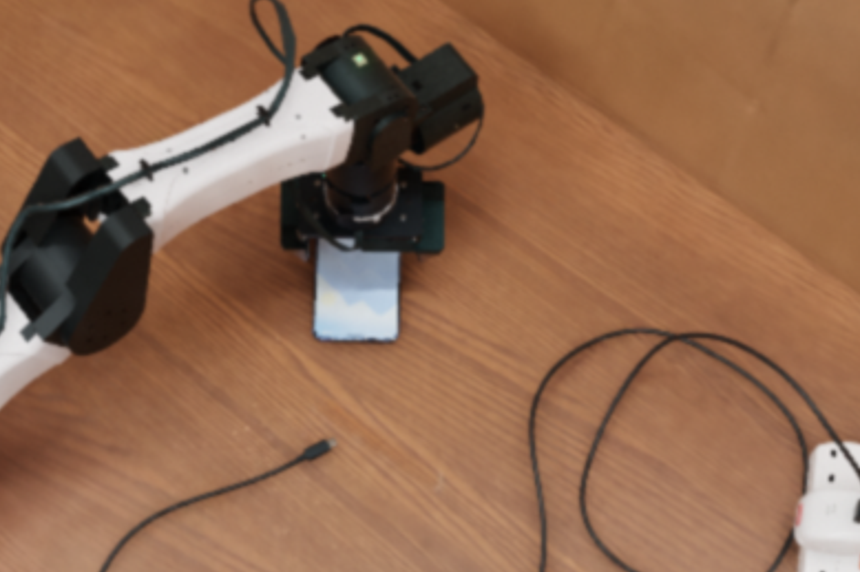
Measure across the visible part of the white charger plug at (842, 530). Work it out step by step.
True size ~ 5.5 cm
Endpoints: (842, 488), (842, 555)
Size in pixels = 555 - 488 = 67 px
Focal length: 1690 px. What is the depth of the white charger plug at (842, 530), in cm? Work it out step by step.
Depth = focal length * true size / size in pixels = 1690 * 5.5 / 67 = 138.7 cm
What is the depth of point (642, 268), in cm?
149.8
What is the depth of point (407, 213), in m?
1.387
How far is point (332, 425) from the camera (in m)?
1.445
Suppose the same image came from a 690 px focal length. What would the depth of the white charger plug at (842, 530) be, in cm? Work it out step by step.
Depth = focal length * true size / size in pixels = 690 * 5.5 / 67 = 56.6 cm
